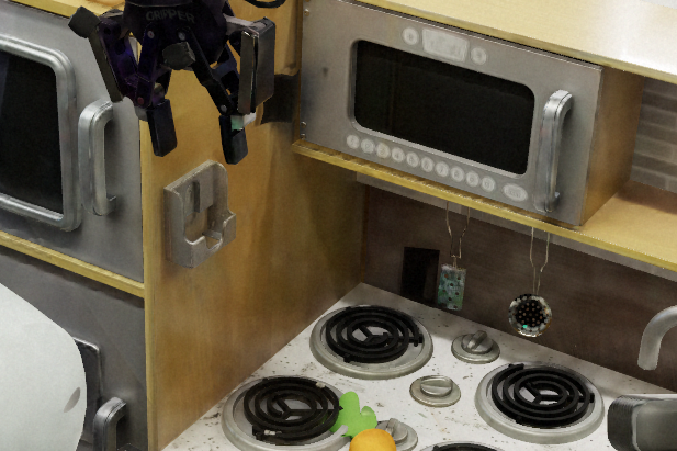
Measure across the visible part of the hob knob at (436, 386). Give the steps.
Actual size ≈ 3.4 cm
Opposite edges: (420, 386), (452, 386)
Size in the image = 452 - 420 = 32 px
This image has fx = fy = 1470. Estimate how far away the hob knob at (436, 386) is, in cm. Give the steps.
Depth = focal length × actual size / size in the image = 1470 × 3.4 / 32 = 156.2 cm
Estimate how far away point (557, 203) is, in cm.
135.5
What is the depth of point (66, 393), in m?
0.589
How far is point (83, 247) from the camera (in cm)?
136.2
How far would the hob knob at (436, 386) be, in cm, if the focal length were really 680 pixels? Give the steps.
Depth = focal length × actual size / size in the image = 680 × 3.4 / 32 = 72.2 cm
